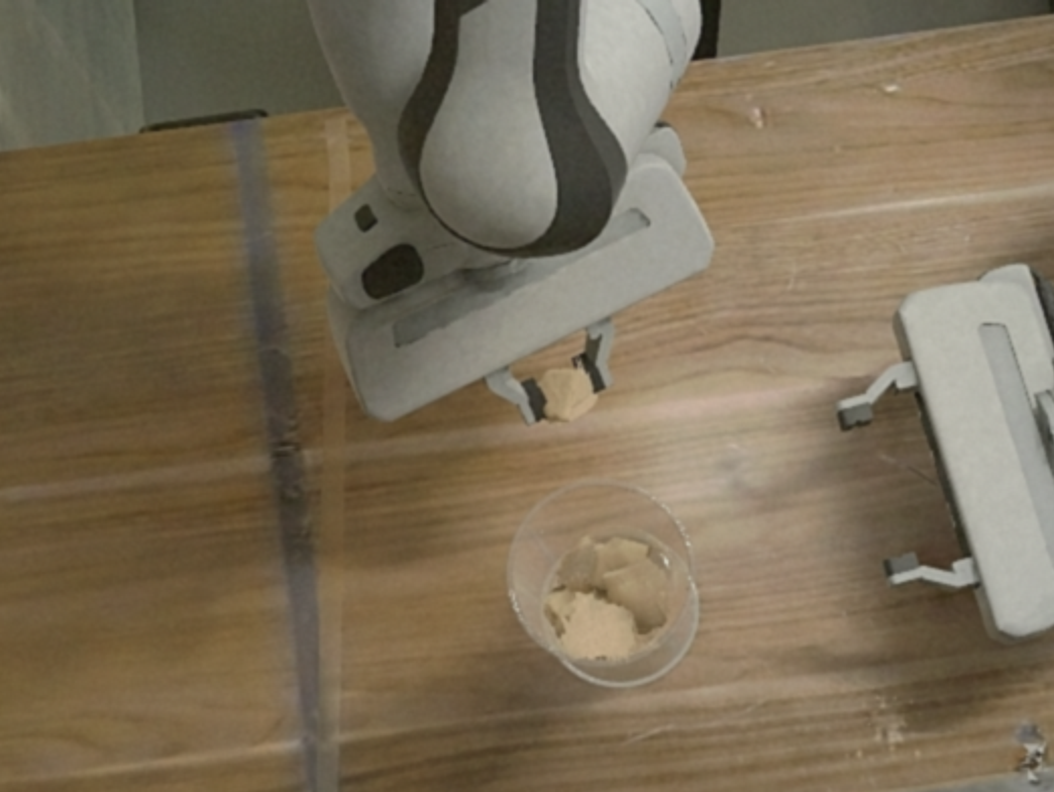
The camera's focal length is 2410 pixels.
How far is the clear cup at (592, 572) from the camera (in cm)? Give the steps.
Real span ≈ 9.4 cm
Edge pixels: (506, 572), (696, 572)
Span in the image = 696 − 506 = 190 px
Depth = focal length × real span ÷ span in the image = 2410 × 9.4 ÷ 190 = 119.2 cm
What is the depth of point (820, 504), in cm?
144.8
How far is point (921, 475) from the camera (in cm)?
144.9
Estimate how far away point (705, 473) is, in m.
1.454
